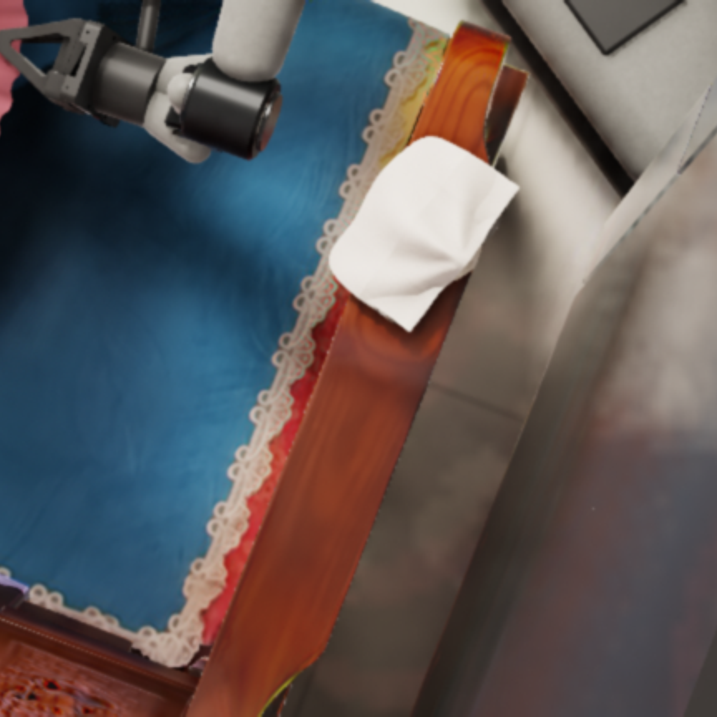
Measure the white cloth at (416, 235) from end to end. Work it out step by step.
Real size ≈ 13.2 cm
Edges: (372, 306), (469, 152)
Apparent size = sqrt((469 - 372)^2 + (306 - 152)^2) = 182 px
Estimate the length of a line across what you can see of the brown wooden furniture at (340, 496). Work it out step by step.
Real size ≈ 7.7 cm
Edges: (280, 473), (378, 511)
Apparent size = sqrt((378 - 280)^2 + (511 - 473)^2) = 105 px
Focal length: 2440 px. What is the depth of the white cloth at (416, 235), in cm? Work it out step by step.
Distance = focal length * real size / apparent size = 2440 * 13.2 / 182 = 177.0 cm
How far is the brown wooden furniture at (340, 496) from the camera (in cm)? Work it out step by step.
Distance = focal length * real size / apparent size = 2440 * 7.7 / 105 = 178.9 cm
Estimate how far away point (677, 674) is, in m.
0.700
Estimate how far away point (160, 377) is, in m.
2.034
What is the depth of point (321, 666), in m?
2.429
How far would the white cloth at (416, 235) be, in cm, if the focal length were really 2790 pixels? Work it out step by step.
Distance = focal length * real size / apparent size = 2790 * 13.2 / 182 = 202.4 cm
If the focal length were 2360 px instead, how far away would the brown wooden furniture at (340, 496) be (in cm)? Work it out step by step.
Distance = focal length * real size / apparent size = 2360 * 7.7 / 105 = 173.1 cm
